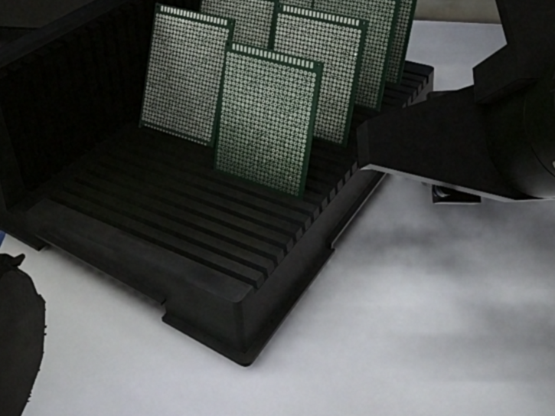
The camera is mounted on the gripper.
Along the line the hand is pointing, how far ahead of the fingertips does the spot at (230, 206) lie? Tell me briefly.

Roughly 7.4 inches.

How far the fingers are from the spot at (202, 155)? Tell me briefly.

Close to 10.9 inches.

Determine how far the end effector tips are from the green circuit board seen at (270, 154). Tell me briefly.

My estimate: 9.4 inches.

